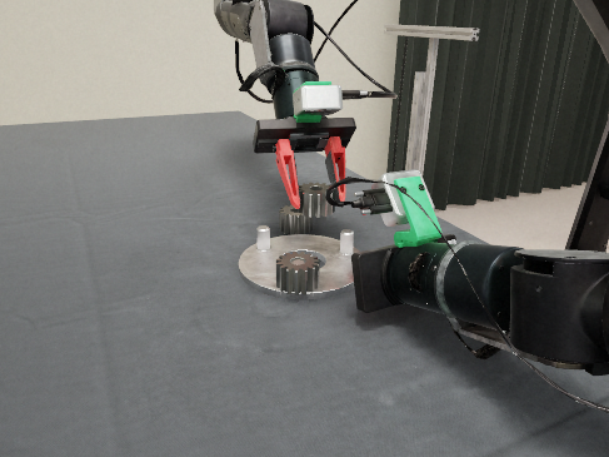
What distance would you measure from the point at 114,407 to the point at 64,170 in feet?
2.03

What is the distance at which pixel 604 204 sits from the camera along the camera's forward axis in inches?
30.94

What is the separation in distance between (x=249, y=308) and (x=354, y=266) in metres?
0.11

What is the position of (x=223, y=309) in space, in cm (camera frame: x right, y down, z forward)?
(-7.5, 7.5, 46.2)

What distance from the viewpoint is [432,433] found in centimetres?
32.7

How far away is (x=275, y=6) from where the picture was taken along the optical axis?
575mm

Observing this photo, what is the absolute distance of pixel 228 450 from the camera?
1.030 feet

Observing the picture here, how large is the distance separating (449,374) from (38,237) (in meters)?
0.50

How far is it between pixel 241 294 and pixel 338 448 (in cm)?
20.5

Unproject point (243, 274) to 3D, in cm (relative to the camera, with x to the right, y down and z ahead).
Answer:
(-6.2, 4.7, 50.8)

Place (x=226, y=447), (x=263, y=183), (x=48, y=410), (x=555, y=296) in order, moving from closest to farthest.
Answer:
(x=555, y=296) → (x=226, y=447) → (x=48, y=410) → (x=263, y=183)

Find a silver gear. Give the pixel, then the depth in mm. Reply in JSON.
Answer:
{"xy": [307, 272], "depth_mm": 461}

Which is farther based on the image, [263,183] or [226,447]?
[263,183]

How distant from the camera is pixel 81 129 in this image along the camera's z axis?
1150mm

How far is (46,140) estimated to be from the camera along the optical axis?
1.05 meters

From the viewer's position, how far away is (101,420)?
0.34 meters

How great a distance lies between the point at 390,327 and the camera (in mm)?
438

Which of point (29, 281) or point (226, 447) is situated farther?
point (29, 281)
